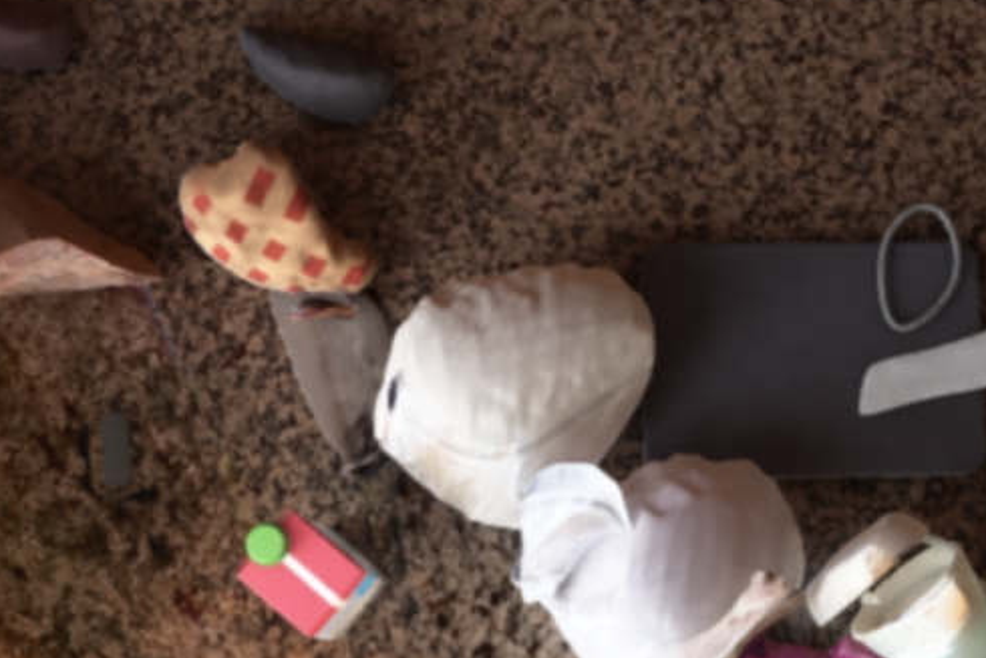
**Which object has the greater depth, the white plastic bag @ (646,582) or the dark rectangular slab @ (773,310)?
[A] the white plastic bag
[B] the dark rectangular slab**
[B] the dark rectangular slab

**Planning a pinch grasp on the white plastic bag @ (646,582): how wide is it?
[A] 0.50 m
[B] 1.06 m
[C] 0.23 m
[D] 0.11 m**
[C] 0.23 m

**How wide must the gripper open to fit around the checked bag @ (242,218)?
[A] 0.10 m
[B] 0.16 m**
[B] 0.16 m

